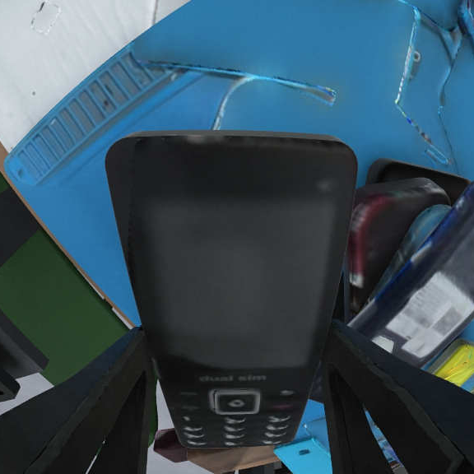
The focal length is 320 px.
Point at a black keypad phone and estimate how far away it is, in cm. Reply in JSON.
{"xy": [253, 208], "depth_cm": 6.9}
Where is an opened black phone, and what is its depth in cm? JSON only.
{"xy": [465, 269], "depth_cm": 11.0}
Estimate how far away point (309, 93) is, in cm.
13.2
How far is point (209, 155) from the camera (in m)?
0.064
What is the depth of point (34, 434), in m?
0.040
